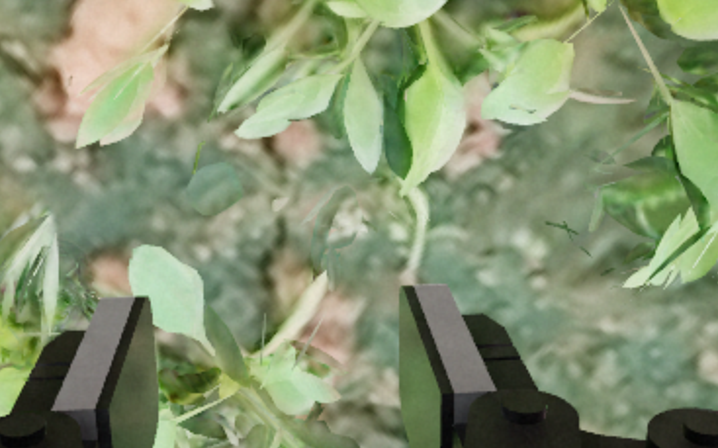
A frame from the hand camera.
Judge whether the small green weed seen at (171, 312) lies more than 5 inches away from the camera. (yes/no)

yes

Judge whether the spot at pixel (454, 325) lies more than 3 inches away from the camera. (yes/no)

yes

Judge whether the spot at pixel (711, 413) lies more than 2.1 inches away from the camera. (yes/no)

yes

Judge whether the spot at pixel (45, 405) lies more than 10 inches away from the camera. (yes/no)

no

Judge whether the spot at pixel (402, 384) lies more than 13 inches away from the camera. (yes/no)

no

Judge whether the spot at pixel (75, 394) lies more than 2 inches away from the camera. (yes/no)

yes

